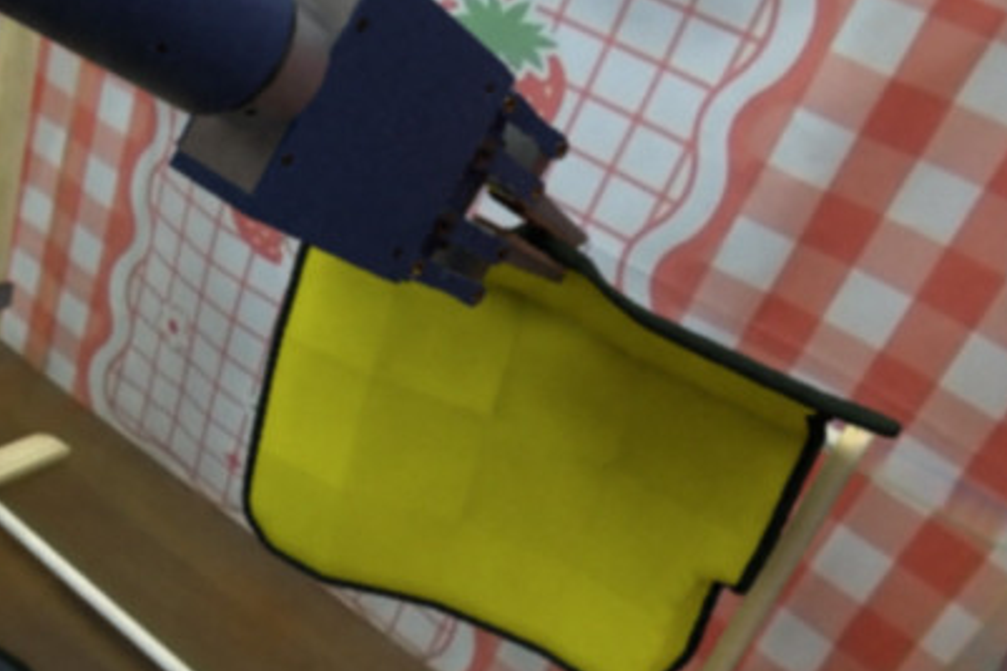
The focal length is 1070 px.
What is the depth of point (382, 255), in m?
0.347
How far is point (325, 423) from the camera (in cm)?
59.5
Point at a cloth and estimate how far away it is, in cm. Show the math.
Position in the image: (458, 466)
Edge pixels: (271, 339), (773, 547)
Span in the image = sqrt((773 - 271)^2 + (547 - 339)^2) = 543 px
Real span: about 28.2 cm
Distance = focal length * real span / span in the image = 1070 * 28.2 / 543 = 55.6 cm
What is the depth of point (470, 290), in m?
0.400
